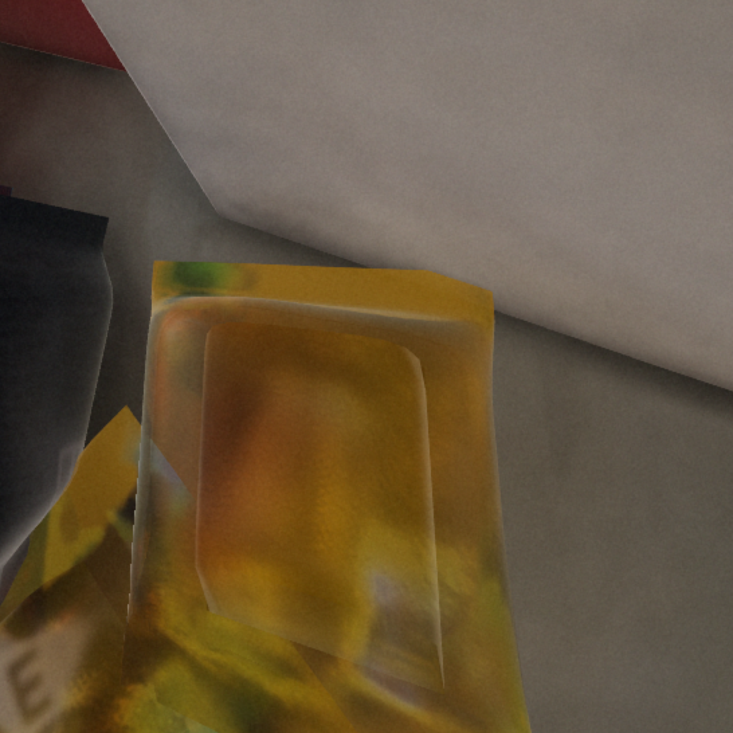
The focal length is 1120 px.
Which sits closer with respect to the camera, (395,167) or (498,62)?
(498,62)

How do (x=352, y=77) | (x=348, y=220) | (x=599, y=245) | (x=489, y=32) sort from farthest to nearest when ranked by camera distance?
(x=348, y=220), (x=599, y=245), (x=352, y=77), (x=489, y=32)

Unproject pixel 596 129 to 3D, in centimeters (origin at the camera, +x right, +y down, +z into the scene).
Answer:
(3.0, -3.1, 14.8)

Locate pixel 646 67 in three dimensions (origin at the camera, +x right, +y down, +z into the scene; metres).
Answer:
(0.032, -0.034, 0.130)

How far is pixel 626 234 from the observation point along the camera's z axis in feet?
0.57

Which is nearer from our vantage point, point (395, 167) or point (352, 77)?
point (352, 77)

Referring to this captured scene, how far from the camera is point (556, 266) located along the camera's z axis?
0.20 metres

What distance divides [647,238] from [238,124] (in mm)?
72

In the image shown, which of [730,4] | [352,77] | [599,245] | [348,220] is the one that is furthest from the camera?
[348,220]

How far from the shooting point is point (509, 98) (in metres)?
0.15

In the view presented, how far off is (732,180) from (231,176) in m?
0.10

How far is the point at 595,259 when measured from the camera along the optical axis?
0.616ft

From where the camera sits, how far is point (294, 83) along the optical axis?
0.557 ft

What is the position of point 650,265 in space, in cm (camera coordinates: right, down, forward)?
(4.5, -1.6, 18.1)

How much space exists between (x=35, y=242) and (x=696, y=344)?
0.403ft

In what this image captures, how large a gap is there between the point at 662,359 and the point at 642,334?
1.1cm

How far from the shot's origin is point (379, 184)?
19.4cm

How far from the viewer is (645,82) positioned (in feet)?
0.44

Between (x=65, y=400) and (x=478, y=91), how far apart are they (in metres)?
0.10

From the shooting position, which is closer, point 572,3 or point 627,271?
point 572,3

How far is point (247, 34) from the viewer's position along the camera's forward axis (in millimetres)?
160

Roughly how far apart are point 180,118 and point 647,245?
0.281 feet

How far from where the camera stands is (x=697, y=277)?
178 millimetres
